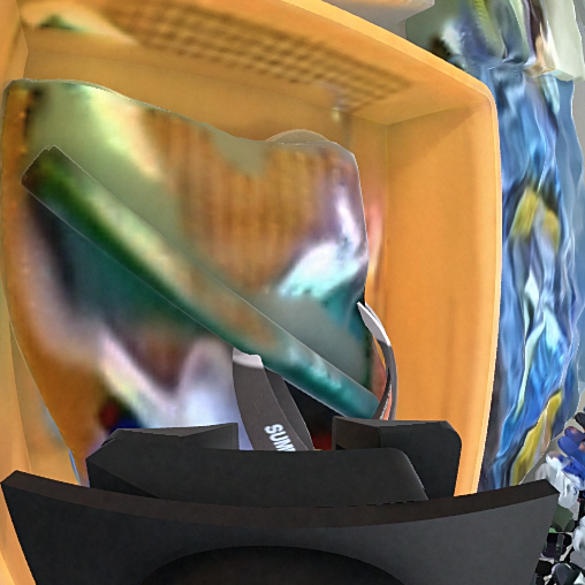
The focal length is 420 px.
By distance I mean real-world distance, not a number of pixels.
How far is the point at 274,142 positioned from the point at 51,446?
18.9 cm

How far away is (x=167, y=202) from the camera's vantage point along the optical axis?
0.157 m

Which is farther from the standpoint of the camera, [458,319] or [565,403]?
[565,403]

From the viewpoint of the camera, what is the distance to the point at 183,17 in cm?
14.2

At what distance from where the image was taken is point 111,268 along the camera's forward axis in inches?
5.56

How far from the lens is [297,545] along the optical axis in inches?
2.34

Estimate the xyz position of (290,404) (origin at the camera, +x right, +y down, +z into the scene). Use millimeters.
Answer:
(-1, 52, 188)

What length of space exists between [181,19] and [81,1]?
0.143 feet

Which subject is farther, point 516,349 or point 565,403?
point 565,403

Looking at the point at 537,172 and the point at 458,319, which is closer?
the point at 458,319

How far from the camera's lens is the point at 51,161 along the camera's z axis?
0.118 m

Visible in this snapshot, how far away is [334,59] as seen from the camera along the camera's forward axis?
18.3cm

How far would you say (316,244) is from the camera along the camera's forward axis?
0.194 m

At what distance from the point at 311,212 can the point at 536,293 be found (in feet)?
0.920

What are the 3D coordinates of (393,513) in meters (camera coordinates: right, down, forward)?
(0.017, 0.037, 0.062)

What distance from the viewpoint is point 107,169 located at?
0.139m

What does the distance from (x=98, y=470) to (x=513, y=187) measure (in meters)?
0.340
